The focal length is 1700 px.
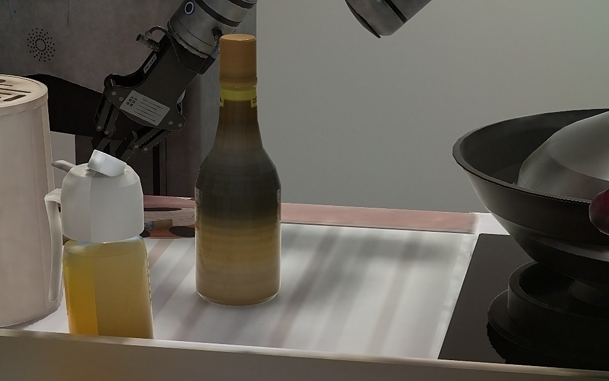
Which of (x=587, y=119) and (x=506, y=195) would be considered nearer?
(x=506, y=195)

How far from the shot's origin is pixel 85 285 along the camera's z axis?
1341 millimetres

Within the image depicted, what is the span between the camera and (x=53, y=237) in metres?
1.40

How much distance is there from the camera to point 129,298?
1.35 metres

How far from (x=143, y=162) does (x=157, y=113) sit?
1.514 feet

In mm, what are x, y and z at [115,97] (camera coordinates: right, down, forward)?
(-185, -91, 1658)

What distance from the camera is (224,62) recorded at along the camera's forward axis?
1.52 m

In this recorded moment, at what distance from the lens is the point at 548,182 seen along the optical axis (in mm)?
1401

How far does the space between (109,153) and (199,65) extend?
1.725ft

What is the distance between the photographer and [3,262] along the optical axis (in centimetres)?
148.3

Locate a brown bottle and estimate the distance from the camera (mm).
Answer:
[241,171], 1524 mm

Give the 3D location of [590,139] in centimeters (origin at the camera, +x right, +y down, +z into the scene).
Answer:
(23.9, -4.3, 141.9)

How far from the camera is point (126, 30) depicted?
6.268 feet

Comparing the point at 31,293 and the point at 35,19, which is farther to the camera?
the point at 35,19

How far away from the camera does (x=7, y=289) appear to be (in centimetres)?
149.0

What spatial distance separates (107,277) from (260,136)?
264 millimetres

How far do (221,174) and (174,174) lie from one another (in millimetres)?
601

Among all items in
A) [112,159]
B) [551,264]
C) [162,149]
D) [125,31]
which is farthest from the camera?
[162,149]
